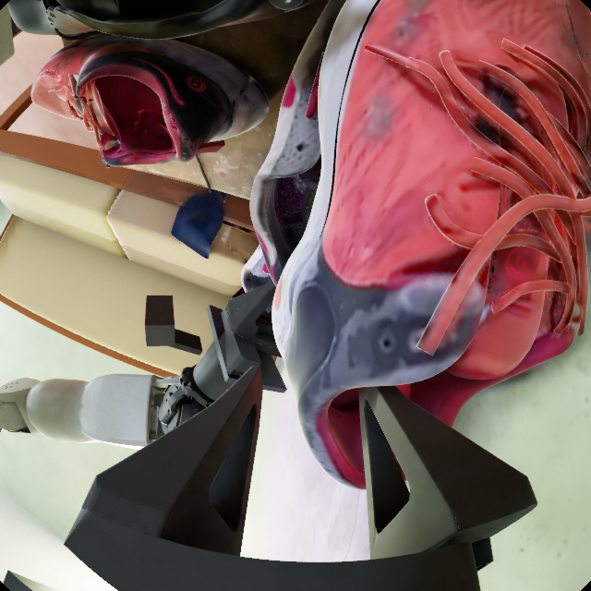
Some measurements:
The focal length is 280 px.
With respect to the gripper, is the red shoe near (174, 104) located on the left or on the right? Reply in plain English. Going by the photo, left.
With respect to the gripper, is the surface at (169, 61) located on the left or on the right? Reply in plain English. Going by the photo, left.
With respect to the gripper, is the surface at (219, 347) located on the left or on the right? Reply in plain English. Going by the photo, left.
With respect to the gripper, is the surface at (277, 18) located on the left or on the right? Reply in plain English. Going by the photo, left.
How far in the gripper's pointing direction does the red shoe near (174, 104) lie beyond the fingertips? Give it in meters. Reply in plain English. Approx. 0.095 metres.
